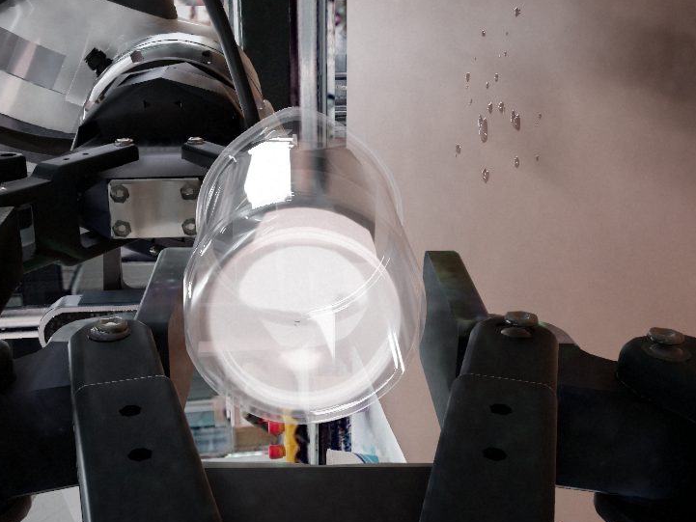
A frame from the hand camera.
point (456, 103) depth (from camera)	0.798 m
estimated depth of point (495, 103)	0.693 m
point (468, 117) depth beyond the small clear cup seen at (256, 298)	0.616 m
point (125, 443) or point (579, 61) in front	point (125, 443)
